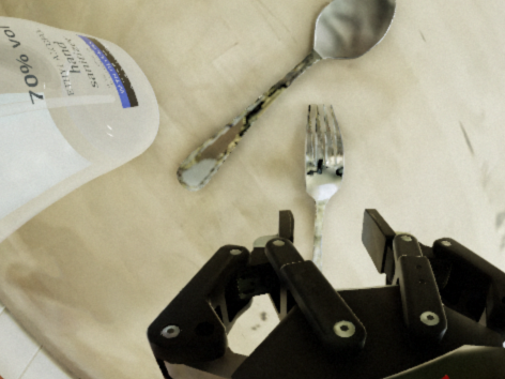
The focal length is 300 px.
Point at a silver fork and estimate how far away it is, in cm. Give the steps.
Location: (320, 176)
Edge pixels: (304, 187), (340, 187)
Apparent span = 340 - 304 = 36 px
Real span ≈ 2.5 cm
Distance from the camera = focal length * real span / apparent span = 300 * 2.5 / 36 = 20.8 cm
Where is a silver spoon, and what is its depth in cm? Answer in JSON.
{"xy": [353, 19], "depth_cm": 16.1}
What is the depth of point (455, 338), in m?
0.07
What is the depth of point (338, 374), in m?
0.07
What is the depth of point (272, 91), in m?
0.18
